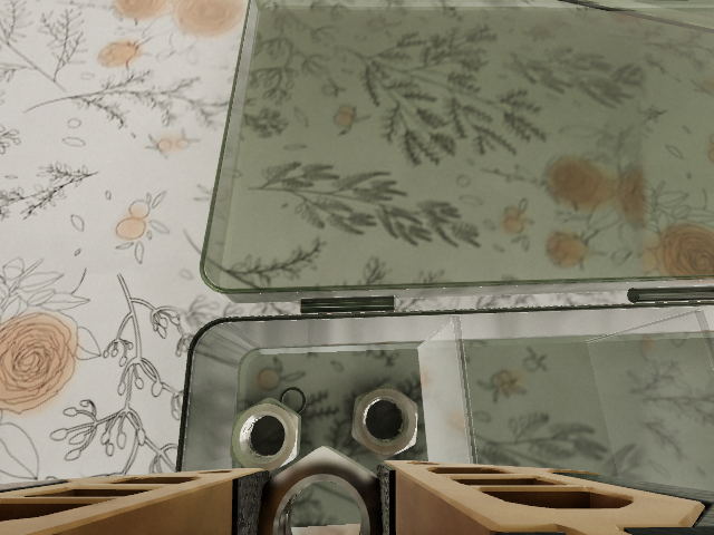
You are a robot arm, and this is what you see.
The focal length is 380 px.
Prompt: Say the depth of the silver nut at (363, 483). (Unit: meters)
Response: Its depth is about 0.07 m.

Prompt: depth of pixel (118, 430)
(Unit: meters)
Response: Looks like 0.15 m.

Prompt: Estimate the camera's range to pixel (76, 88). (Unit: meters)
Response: Close to 0.20 m.

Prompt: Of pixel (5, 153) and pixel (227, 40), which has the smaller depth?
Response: Pixel (5, 153) is nearer the lens.

